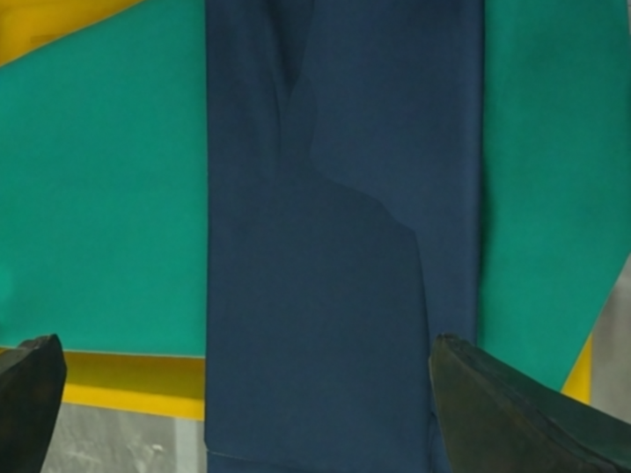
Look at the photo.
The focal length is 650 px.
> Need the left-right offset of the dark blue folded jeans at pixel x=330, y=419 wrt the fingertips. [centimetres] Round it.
right: 3
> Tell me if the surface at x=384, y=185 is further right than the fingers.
Yes.
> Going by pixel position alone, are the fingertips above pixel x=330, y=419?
Yes.
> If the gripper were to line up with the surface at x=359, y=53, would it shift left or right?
right
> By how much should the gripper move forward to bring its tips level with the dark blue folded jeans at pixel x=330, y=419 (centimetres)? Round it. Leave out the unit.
6
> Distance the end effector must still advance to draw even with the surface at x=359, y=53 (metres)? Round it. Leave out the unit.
0.17
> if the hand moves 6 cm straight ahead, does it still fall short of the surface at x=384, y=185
Yes.
